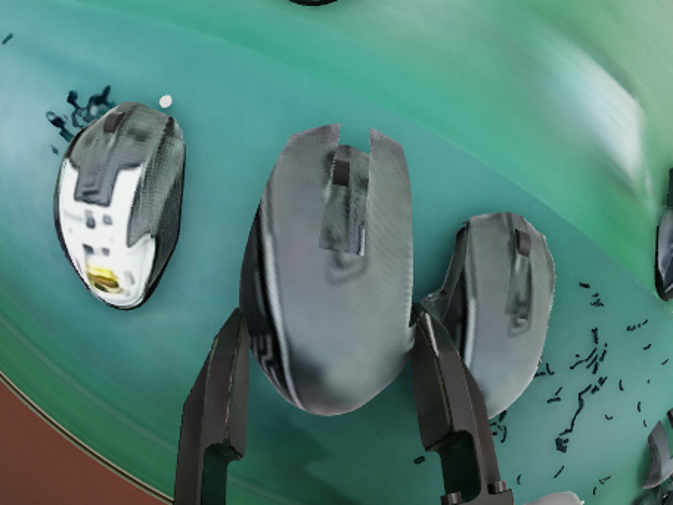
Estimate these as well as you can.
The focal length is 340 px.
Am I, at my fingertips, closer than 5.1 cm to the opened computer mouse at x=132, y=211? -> no
